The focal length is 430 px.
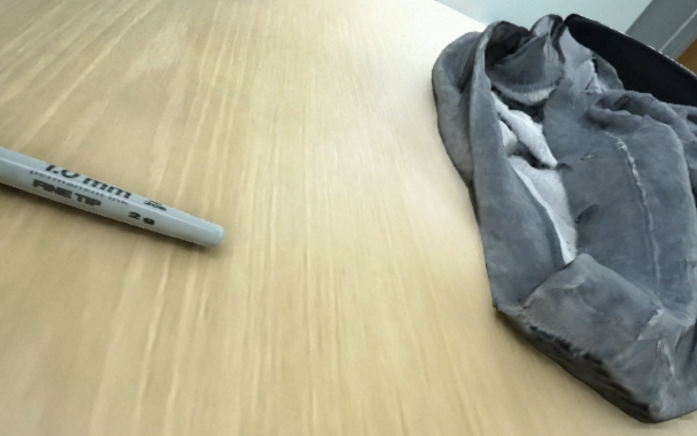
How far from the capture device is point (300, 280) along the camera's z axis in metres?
0.17

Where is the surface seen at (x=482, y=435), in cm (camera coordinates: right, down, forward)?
(4.9, 7.9, 15.5)

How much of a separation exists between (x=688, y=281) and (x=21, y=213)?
0.966ft

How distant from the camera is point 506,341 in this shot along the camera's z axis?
7.66 inches

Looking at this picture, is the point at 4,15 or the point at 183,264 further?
the point at 4,15

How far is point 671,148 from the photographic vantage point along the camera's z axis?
0.27 m

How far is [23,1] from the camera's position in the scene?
233mm

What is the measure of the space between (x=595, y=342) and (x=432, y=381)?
78 mm

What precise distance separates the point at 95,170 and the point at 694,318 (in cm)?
27.4

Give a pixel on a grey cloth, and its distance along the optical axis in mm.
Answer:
(572, 160), 303 mm

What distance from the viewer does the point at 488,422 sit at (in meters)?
0.16

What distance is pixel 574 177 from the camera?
29.6 centimetres

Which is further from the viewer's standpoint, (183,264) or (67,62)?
(67,62)

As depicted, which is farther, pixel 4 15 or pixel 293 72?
pixel 293 72

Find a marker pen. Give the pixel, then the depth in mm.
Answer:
(129, 210), 153 mm

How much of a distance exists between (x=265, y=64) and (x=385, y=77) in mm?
112

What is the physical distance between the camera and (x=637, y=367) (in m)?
0.18

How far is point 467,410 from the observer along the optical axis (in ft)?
0.53

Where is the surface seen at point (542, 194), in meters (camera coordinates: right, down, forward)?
(0.138, -0.017, 0.302)
